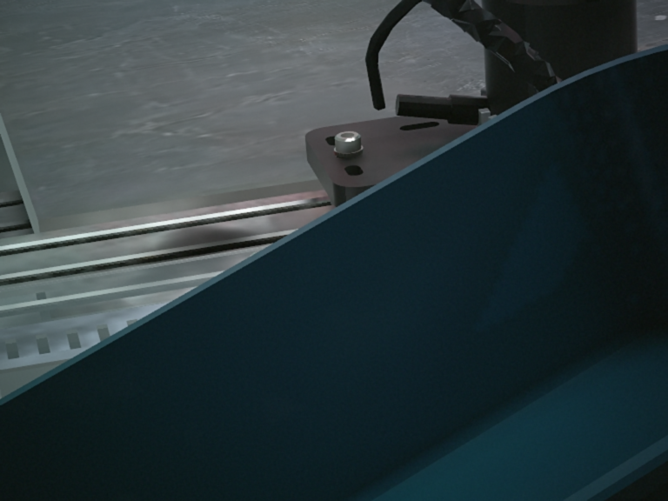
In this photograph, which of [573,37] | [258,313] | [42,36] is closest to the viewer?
[258,313]

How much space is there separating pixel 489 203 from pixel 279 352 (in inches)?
2.26

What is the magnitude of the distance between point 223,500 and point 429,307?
0.062m

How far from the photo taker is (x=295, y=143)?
0.910m

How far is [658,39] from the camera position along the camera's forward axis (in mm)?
1006

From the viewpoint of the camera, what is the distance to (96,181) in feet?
2.903

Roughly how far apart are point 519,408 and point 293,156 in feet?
1.427

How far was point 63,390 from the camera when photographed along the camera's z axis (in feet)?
1.429

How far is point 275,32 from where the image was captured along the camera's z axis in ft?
3.496

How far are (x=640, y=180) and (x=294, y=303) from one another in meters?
0.084

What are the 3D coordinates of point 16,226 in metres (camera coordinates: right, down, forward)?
(-0.137, -0.010, 0.901)

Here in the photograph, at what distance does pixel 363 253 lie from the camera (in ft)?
1.488

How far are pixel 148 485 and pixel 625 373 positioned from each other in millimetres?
109

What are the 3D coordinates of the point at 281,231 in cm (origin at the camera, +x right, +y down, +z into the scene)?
(-2.1, -0.7, 82.7)

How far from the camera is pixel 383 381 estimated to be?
459mm

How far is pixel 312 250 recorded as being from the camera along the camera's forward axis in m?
0.449

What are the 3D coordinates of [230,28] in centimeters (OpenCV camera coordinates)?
(-5.3, -11.5, 107.9)

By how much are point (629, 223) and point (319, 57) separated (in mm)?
560

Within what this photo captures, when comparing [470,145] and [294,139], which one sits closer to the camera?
[470,145]

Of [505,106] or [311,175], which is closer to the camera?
[505,106]

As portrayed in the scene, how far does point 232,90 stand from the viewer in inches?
38.77

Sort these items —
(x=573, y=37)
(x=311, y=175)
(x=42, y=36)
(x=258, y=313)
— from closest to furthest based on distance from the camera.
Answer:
(x=258, y=313) < (x=573, y=37) < (x=311, y=175) < (x=42, y=36)

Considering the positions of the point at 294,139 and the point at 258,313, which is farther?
the point at 294,139
